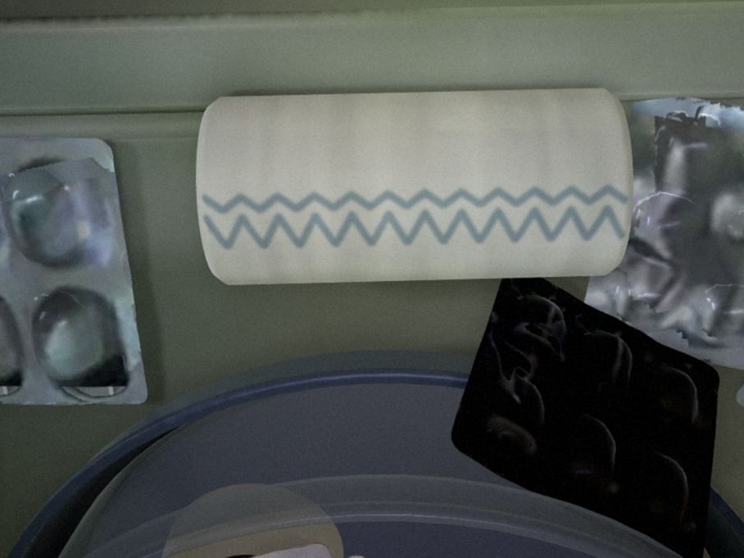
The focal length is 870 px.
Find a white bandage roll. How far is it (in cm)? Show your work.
Position in the image: (405, 217)
Endpoints: (196, 191), (633, 180)
Apparent size = √((633 − 196)² + (191 − 180)²) = 437 px
Physical size ≈ 7.7 cm
Depth = focal length × physical size / apparent size = 870 × 7.7 / 437 = 15.3 cm
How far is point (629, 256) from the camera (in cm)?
19.4
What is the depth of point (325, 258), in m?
0.159
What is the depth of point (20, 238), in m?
0.186
